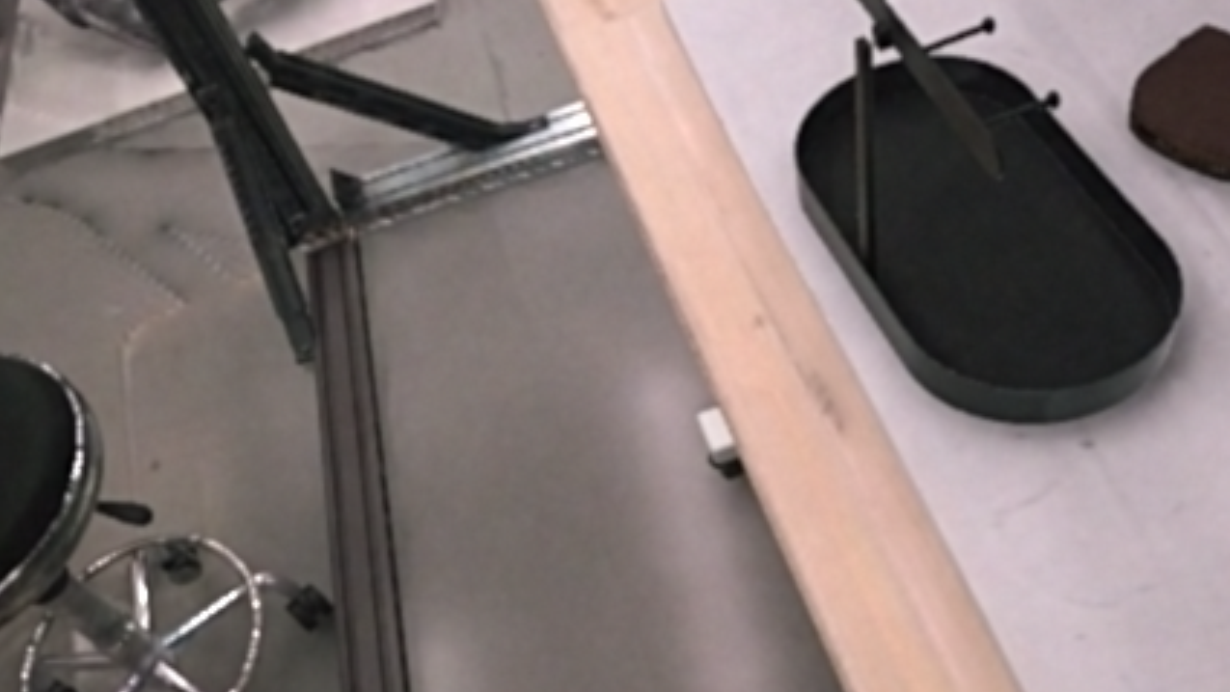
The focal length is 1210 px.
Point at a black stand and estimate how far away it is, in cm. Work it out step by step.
Pixel: (973, 302)
Opposite edges: (825, 248), (1035, 93)
Apparent size = √((1035 - 825)² + (248 - 93)²) = 261 px
Physical size ≈ 16.8 cm
Distance = focal length · physical size / apparent size = 1210 · 16.8 / 261 = 77.9 cm
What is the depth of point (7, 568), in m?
1.036
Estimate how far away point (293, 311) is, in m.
1.717
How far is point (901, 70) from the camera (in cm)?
82.0
